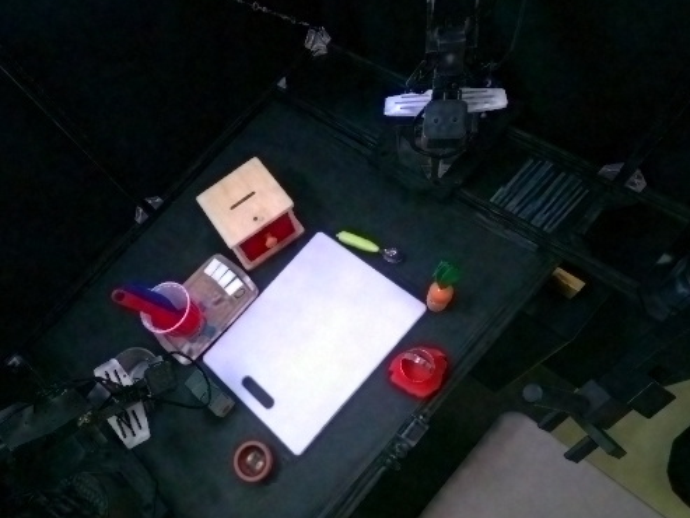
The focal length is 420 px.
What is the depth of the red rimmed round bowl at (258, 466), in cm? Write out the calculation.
Real size ~ 6.7 cm
Edge pixels: (253, 441), (253, 481)
Apparent size = 481 - 441 = 40 px
Depth = focal length * real size / apparent size = 420 * 6.7 / 40 = 70.3 cm
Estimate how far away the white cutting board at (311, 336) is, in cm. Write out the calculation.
Real size ~ 36.2 cm
Edge pixels: (249, 408), (372, 267)
Apparent size = sqrt((372 - 249)**2 + (408 - 267)**2) = 187 px
Depth = focal length * real size / apparent size = 420 * 36.2 / 187 = 81.3 cm
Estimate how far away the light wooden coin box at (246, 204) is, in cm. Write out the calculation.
Real size ~ 18.3 cm
Edge pixels: (226, 175), (278, 250)
Apparent size = sqrt((278 - 226)**2 + (250 - 175)**2) = 91 px
Depth = focal length * real size / apparent size = 420 * 18.3 / 91 = 84.5 cm
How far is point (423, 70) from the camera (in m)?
0.718
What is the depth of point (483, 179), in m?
0.842
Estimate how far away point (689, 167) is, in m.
0.699
